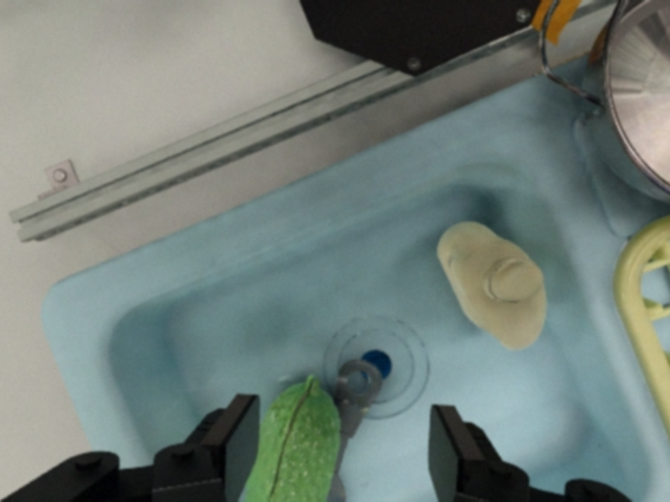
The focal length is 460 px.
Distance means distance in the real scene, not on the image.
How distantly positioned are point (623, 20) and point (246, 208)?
0.167 m

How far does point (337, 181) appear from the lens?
192mm

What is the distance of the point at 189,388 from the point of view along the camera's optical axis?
10.13 inches

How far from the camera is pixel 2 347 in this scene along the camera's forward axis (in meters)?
0.316

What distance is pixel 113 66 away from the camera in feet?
0.974

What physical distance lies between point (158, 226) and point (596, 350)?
0.847ft

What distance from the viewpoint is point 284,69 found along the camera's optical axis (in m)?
0.287

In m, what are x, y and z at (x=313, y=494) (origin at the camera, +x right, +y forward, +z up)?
(-0.011, 0.227, -0.120)

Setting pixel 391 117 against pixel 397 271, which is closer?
pixel 397 271

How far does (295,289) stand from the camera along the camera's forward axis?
0.257m

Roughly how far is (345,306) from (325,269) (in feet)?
0.076

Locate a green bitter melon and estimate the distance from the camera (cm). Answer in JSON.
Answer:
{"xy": [318, 430], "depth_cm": 22.6}

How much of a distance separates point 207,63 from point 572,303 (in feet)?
0.823

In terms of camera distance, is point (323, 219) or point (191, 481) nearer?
point (191, 481)

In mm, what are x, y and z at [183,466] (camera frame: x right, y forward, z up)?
(-33, 100, -47)

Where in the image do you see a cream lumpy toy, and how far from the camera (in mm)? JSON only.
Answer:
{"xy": [510, 275], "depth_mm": 150}

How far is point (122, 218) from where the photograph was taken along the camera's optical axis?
0.303 metres

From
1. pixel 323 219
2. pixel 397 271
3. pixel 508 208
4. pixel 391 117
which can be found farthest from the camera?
pixel 391 117

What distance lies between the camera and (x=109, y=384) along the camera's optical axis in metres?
0.207
